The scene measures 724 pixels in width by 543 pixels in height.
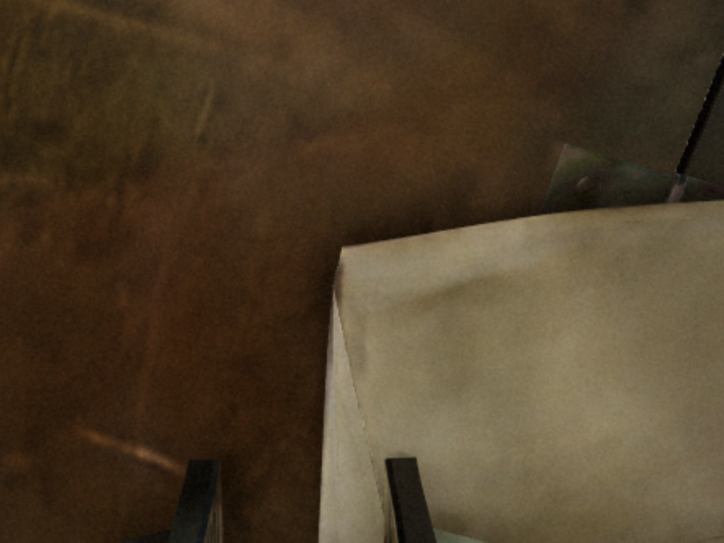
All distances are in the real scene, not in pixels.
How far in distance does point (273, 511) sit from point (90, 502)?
0.048 meters

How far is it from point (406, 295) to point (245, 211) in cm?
4.3

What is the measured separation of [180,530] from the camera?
154 mm

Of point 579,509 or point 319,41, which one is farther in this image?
point 579,509

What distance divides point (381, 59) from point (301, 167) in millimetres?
31

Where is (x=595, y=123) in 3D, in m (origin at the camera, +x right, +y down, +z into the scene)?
(0.054, -0.035, 0.190)

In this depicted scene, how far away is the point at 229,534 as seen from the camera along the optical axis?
0.694 feet

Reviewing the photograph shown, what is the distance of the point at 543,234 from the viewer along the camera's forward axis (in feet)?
0.623

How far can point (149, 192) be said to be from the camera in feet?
0.615

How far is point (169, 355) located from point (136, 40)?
0.250 feet

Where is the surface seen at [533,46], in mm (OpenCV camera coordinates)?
(39, -51, 184)

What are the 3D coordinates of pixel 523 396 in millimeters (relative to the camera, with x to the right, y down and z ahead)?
(40, 31, 201)

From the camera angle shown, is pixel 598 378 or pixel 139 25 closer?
pixel 139 25

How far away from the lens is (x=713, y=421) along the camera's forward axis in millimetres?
214

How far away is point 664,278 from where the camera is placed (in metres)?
0.198

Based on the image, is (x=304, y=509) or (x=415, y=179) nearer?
(x=415, y=179)

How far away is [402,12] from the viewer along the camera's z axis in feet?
0.592

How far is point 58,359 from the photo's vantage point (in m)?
0.197

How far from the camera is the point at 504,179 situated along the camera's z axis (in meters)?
0.192

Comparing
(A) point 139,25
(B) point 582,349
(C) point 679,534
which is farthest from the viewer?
(C) point 679,534

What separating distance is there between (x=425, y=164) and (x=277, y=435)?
78 mm

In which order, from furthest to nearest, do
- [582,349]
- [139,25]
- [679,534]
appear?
[679,534] > [582,349] > [139,25]

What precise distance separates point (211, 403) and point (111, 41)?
9.1 cm
